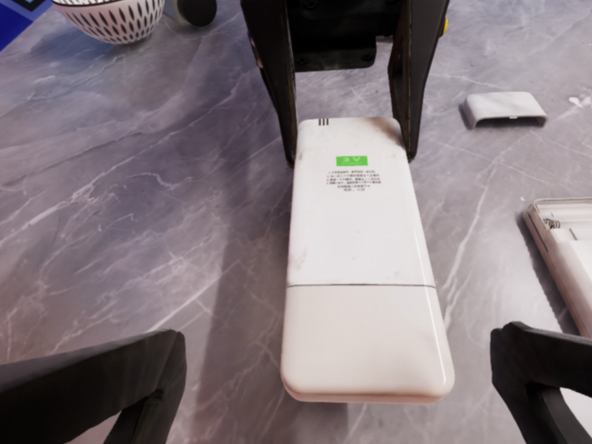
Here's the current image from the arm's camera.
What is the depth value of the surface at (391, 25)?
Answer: Approximately 19.6 cm.
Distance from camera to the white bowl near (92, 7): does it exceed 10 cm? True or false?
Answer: true
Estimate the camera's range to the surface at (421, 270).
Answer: Around 13.1 cm.
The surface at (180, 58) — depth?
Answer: Close to 36.8 cm.
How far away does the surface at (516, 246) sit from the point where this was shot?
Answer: Close to 20.2 cm.
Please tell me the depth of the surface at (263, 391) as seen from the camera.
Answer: 16.6 cm from the camera.
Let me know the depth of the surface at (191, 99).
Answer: The surface at (191, 99) sits about 31.8 cm away.
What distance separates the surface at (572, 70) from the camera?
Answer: Roughly 30.4 cm from the viewpoint.
